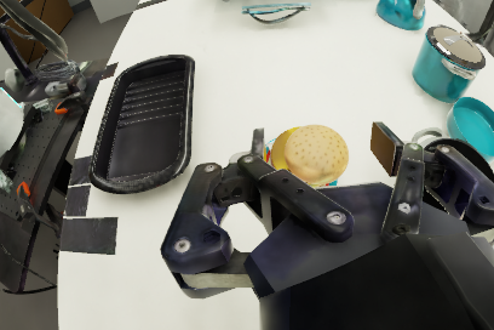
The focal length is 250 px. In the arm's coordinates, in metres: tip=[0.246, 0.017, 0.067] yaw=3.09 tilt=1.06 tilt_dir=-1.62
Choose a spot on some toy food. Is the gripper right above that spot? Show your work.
Toy food: pixel (328, 163)
Where the gripper would land: (309, 174)
Error right in the picture ≈ 0.020 m
Error up in the picture ≈ 0.008 m
Picture right, in the arm's axes = (cos(yaw), sin(yaw)) = (cos(3.09), sin(3.09)) = (-0.999, 0.052)
Picture up, in the arm's axes = (-sin(yaw), cos(yaw)) = (-0.052, -0.999)
Move = error right × picture right + error up × picture up = 0.020 × (-0.999, 0.052) + 0.008 × (-0.052, -0.999) = (-0.020, -0.007) m
Target = tip + move = (0.246, 0.017) + (-0.020, -0.007) = (0.226, 0.010) m
Length of the move = √((-0.020)² + (-0.007)²) = 0.021 m
Lined up (within 0.02 m)? 0.021 ≥ 0.02, so no
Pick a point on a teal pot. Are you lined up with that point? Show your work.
Teal pot: pixel (449, 78)
Where the gripper would land: (309, 174)
Error right in the picture ≈ 0.246 m
Error up in the picture ≈ 0.138 m
Picture right, in the arm's axes = (cos(yaw), sin(yaw)) = (cos(3.09), sin(3.09)) = (-0.999, 0.052)
Picture up, in the arm's axes = (-sin(yaw), cos(yaw)) = (-0.052, -0.999)
Move = error right × picture right + error up × picture up = 0.246 × (-0.999, 0.052) + 0.138 × (-0.052, -0.999) = (-0.253, -0.125) m
Target = tip + move = (0.246, 0.017) + (-0.253, -0.125) = (-0.007, -0.108) m
Length of the move = √((-0.253)² + (-0.125)²) = 0.282 m
Lined up (within 0.02 m)? 0.282 ≥ 0.02, so no
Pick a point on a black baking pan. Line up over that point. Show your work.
Black baking pan: pixel (145, 147)
Where the gripper would land: (309, 174)
Error right in the picture ≈ -0.209 m
Error up in the picture ≈ 0.080 m
Picture right, in the arm's axes = (cos(yaw), sin(yaw)) = (cos(3.09), sin(3.09)) = (-0.999, 0.052)
Picture up, in the arm's axes = (-sin(yaw), cos(yaw)) = (-0.052, -0.999)
Move = error right × picture right + error up × picture up = -0.209 × (-0.999, 0.052) + 0.080 × (-0.052, -0.999) = (0.205, -0.091) m
Target = tip + move = (0.246, 0.017) + (0.205, -0.091) = (0.451, -0.074) m
Length of the move = √(0.205² + (-0.091)²) = 0.224 m
Lined up before moving (within 0.02 m)? 0.224 ≥ 0.02, so no
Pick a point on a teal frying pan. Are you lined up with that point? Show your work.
Teal frying pan: pixel (488, 141)
Where the gripper would land: (309, 174)
Error right in the picture ≈ 0.321 m
Error up in the picture ≈ 0.051 m
Picture right, in the arm's axes = (cos(yaw), sin(yaw)) = (cos(3.09), sin(3.09)) = (-0.999, 0.052)
Picture up, in the arm's axes = (-sin(yaw), cos(yaw)) = (-0.052, -0.999)
Move = error right × picture right + error up × picture up = 0.321 × (-0.999, 0.052) + 0.051 × (-0.052, -0.999) = (-0.323, -0.034) m
Target = tip + move = (0.246, 0.017) + (-0.323, -0.034) = (-0.077, -0.017) m
Length of the move = √((-0.323)² + (-0.034)²) = 0.325 m
Lined up (within 0.02 m)? 0.325 ≥ 0.02, so no
